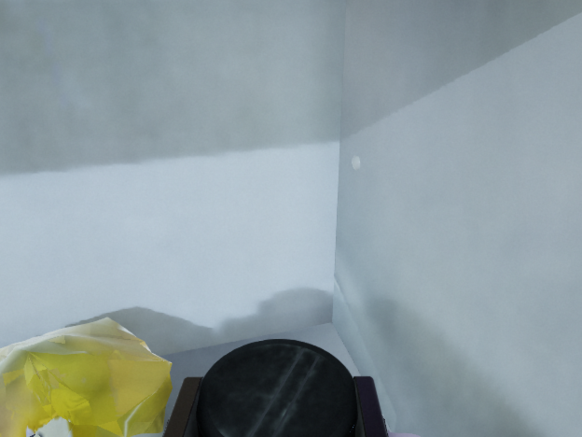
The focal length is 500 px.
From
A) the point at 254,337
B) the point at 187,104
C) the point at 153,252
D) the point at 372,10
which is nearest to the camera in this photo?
the point at 372,10

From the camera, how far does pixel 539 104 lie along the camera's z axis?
0.585ft

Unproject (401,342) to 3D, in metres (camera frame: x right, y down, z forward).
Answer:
(0.070, 0.078, 0.317)

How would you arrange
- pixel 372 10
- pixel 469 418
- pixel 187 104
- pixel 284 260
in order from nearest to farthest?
1. pixel 469 418
2. pixel 372 10
3. pixel 187 104
4. pixel 284 260

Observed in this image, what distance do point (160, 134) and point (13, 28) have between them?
0.101 metres

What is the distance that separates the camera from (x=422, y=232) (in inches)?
10.70

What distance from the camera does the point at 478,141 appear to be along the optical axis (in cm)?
21.4

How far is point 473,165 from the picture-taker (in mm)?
220

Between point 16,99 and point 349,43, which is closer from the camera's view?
point 16,99

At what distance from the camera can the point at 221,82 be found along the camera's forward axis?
13.04 inches

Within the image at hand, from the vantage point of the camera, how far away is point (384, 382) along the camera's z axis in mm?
353

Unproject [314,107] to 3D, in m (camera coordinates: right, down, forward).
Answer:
(0.017, -0.078, 0.357)

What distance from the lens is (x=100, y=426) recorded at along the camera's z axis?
0.836 ft

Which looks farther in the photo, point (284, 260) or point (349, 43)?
point (284, 260)

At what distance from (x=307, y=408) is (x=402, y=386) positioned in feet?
0.597

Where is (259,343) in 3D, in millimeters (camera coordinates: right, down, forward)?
(-12, 47, 189)

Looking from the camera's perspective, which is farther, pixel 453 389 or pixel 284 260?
pixel 284 260

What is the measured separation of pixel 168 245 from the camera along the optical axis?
37.4cm

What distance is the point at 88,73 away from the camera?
1.006 ft

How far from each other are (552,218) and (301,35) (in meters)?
0.212

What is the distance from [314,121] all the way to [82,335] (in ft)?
0.677

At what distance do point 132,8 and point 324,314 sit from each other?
0.285m

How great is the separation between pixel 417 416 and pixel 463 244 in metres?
0.132
